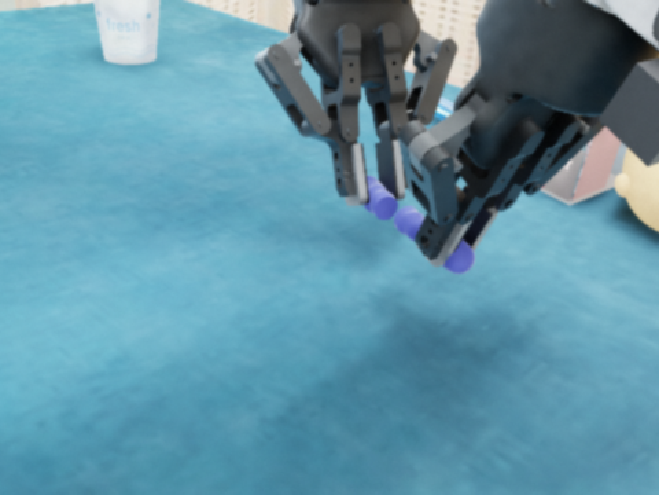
- depth reading for point (345, 425): 36.6 centimeters.
- range point (613, 391) to point (345, 425): 14.1 centimeters.
- lens-to-point (271, 134) distance: 71.1 centimeters.
- point (623, 422) depth estimate: 37.7 centimeters.
